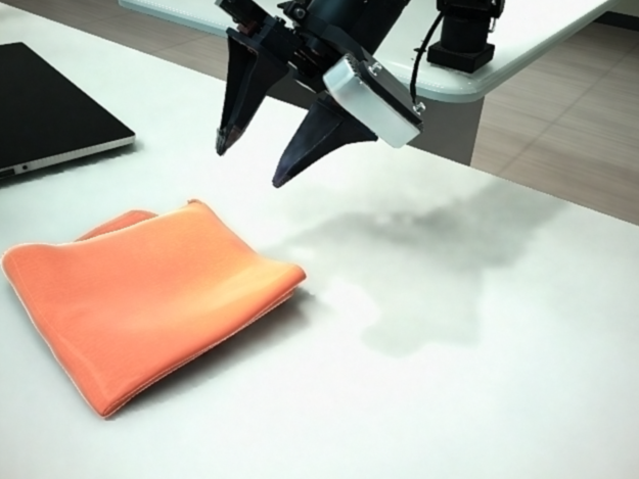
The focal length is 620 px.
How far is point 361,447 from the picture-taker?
33.4 cm

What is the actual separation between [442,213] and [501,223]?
50 mm

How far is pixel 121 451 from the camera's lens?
324mm

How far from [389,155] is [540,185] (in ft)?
5.438

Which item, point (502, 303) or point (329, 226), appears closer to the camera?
point (502, 303)

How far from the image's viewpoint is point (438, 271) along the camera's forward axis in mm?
466

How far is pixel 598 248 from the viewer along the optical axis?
50.2 cm

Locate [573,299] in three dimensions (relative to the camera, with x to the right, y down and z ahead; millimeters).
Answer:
(184, 44, 447)

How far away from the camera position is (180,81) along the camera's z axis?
750 millimetres

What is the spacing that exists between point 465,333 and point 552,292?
3.44 inches

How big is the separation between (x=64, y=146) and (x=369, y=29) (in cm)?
30.8

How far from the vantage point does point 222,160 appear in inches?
23.25

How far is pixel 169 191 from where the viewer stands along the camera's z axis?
540 millimetres

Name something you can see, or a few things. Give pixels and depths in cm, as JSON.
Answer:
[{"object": "orange rag", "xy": [124, 339], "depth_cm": 36.0}]

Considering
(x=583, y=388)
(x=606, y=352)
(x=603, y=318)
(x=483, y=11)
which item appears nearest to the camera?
(x=583, y=388)

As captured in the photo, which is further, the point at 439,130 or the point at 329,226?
the point at 439,130

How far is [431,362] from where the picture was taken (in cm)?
38.9

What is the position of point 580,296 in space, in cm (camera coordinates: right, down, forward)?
(19.1, 4.2, 45.0)
